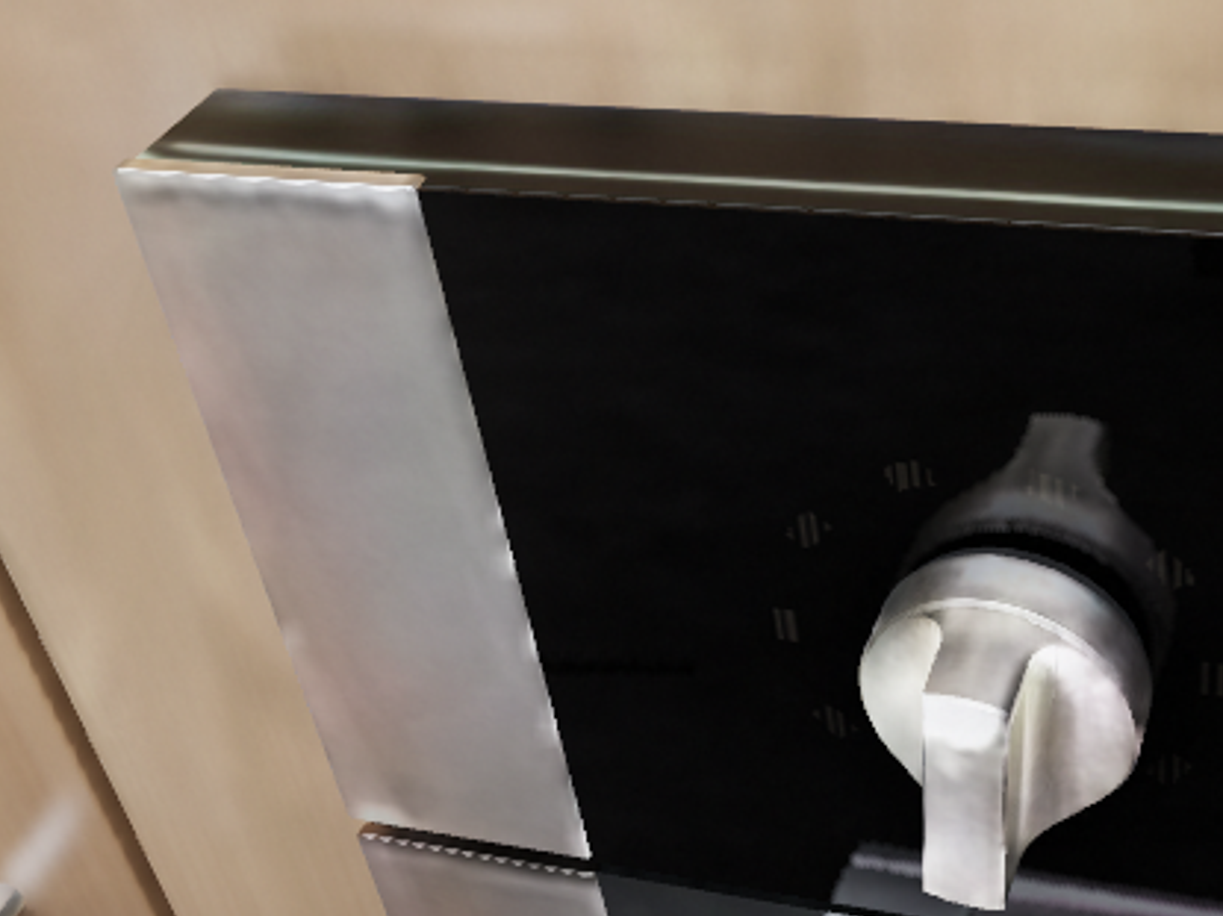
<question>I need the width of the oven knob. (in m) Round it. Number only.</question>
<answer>0.04</answer>
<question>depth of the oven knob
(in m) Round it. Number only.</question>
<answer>0.23</answer>
